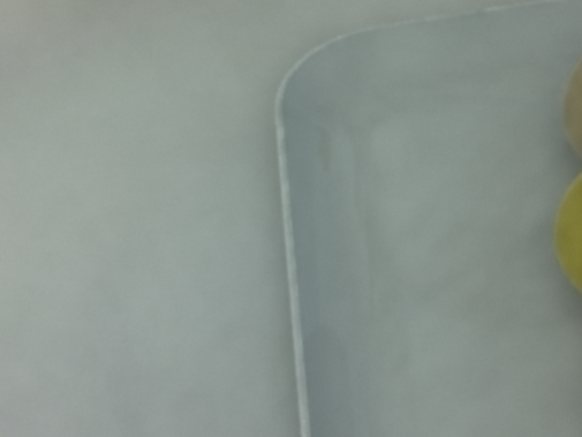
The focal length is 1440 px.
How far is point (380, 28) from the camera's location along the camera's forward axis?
0.457 m

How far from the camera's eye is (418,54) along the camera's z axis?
1.497 feet

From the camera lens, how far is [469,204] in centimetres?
41.6

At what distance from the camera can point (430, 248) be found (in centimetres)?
40.5

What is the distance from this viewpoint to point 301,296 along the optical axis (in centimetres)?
37.7

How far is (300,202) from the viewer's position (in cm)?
40.7

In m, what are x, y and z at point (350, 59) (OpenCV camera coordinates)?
(0.019, -0.050, 0.456)

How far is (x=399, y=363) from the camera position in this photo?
37.5cm

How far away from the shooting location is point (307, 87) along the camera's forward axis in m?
0.448

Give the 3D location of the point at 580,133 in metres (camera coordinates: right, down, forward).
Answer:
(0.081, -0.024, 0.402)

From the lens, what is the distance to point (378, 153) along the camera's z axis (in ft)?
1.435

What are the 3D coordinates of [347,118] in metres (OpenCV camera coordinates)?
(0.018, -0.031, 0.449)
